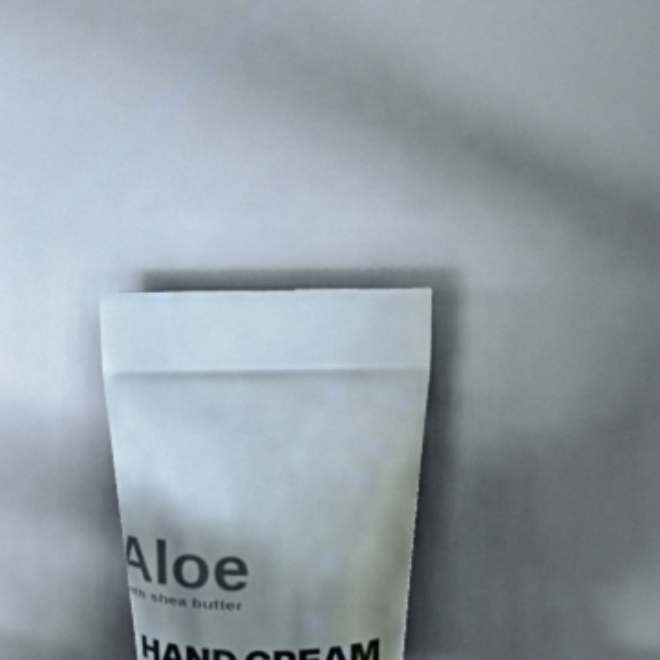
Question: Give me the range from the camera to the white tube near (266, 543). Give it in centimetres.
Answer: 12.7

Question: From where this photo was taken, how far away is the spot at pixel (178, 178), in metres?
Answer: 0.134

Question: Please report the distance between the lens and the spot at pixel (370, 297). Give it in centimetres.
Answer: 12.9

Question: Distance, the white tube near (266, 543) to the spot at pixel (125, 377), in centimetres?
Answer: 2.2

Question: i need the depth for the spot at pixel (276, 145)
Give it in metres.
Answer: 0.133

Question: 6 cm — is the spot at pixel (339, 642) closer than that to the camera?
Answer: no

